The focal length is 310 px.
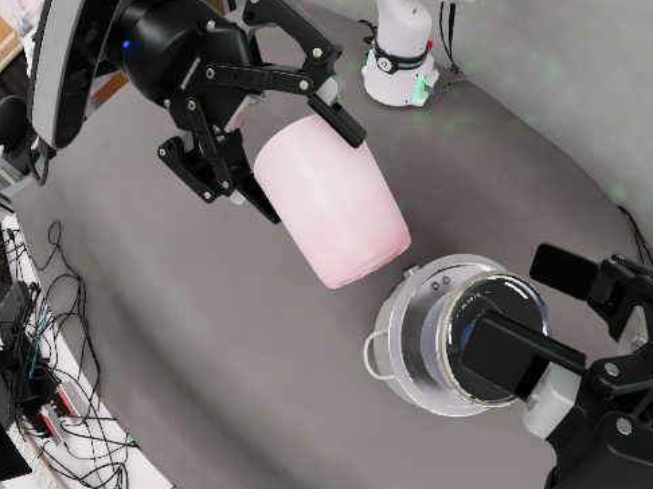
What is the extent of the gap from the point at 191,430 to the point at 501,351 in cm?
59.9

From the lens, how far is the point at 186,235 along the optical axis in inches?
23.31

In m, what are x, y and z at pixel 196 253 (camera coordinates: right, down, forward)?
(-0.259, 0.020, 0.581)

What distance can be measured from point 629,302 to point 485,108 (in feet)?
2.533

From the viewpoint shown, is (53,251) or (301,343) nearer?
(301,343)

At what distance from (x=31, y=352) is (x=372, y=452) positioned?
2.717 ft

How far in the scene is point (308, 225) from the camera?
0.162 metres

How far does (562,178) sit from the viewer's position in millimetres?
632

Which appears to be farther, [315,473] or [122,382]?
[122,382]

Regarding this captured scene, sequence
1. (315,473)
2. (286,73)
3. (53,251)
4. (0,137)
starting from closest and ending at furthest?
(286,73), (315,473), (53,251), (0,137)

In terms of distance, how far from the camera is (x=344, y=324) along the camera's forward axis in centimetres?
54.1

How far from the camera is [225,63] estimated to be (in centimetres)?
14.8

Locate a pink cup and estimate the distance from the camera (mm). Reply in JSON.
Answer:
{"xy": [337, 219], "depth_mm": 154}

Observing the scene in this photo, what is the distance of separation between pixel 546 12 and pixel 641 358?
0.758 meters

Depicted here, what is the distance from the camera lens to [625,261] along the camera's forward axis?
0.114 metres

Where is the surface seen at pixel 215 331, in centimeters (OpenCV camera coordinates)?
(-20.6, 16.3, 53.6)

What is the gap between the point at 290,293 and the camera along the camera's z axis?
1.831 ft

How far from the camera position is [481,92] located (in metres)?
0.706
